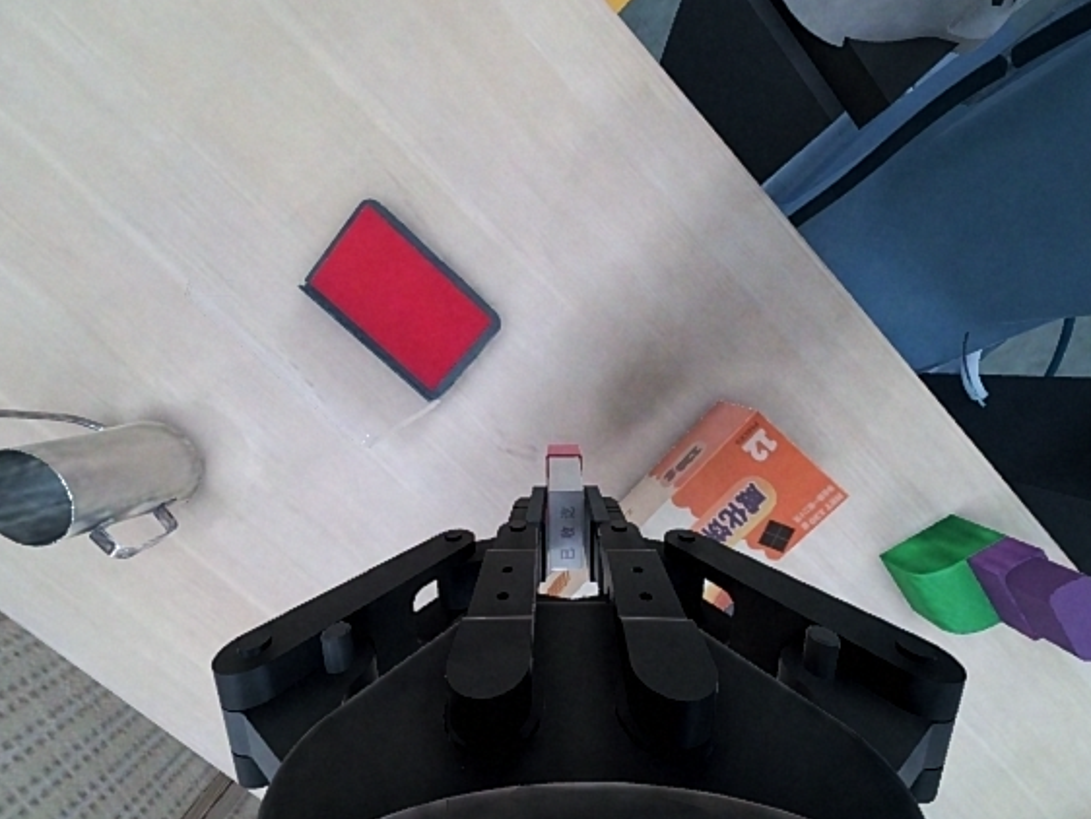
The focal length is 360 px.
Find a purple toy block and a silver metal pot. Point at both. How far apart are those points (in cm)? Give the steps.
Purple toy block: pixel (1020, 581), depth ≈ 22.9 cm
Silver metal pot: pixel (117, 458), depth ≈ 24.7 cm
Offset in the image plane ≈ 59.7 cm
Depth offset = 24.7 − 22.9 = 1.8 cm
Distance = √(offset in the image plane² + depth offset²) = √(59.7² + 1.8²) = 59.7 cm
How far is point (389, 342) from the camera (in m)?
0.27
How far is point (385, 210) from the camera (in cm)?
25.0
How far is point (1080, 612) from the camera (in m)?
0.22
